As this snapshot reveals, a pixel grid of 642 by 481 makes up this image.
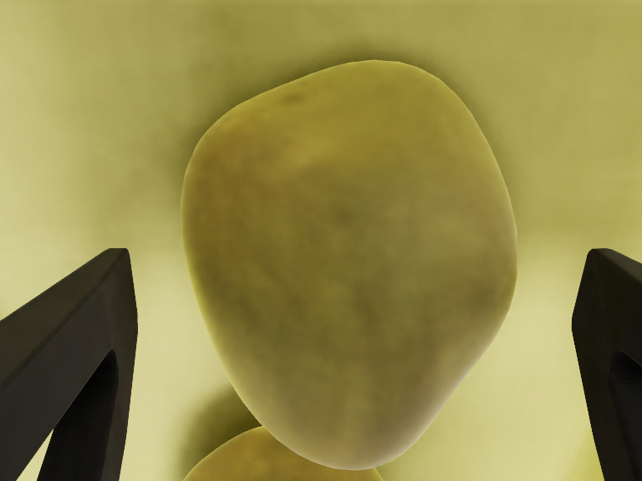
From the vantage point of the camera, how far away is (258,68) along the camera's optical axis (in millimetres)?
131

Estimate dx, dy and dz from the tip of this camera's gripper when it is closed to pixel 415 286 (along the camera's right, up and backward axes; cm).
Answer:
(0.6, 0.1, 2.1)

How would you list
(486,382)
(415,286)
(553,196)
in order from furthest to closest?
(486,382) > (553,196) > (415,286)

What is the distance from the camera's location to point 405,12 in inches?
4.97

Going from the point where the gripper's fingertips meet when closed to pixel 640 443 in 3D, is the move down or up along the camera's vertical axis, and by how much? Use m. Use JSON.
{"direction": "down", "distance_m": 0.019}

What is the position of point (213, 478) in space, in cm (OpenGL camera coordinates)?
(-2.0, -4.4, -15.8)

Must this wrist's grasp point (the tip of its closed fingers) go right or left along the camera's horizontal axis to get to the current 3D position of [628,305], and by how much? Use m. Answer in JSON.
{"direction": "right", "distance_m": 0.032}

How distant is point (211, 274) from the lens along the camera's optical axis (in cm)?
10.9

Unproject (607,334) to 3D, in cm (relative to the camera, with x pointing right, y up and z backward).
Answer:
(3.7, -1.2, -11.1)

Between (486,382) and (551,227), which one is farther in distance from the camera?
(486,382)

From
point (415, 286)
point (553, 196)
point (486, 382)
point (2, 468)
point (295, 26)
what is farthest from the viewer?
point (486, 382)

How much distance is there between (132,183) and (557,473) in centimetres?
11.5

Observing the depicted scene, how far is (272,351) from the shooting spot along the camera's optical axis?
10.7 centimetres

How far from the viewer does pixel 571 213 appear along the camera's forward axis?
14.9cm

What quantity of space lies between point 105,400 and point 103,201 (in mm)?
47

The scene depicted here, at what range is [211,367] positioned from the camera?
169 mm

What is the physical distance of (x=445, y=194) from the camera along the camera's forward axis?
4.03 inches

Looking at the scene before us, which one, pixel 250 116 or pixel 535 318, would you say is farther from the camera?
pixel 535 318

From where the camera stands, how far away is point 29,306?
0.090 metres

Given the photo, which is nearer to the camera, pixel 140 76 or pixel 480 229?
pixel 480 229

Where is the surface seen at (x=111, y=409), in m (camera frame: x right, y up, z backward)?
(-0.026, -0.021, -0.106)

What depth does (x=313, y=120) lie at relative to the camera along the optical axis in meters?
0.106

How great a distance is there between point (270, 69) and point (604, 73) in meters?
0.051

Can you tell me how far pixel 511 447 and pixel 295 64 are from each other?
3.98 inches

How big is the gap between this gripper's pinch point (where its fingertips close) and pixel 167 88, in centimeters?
4.3
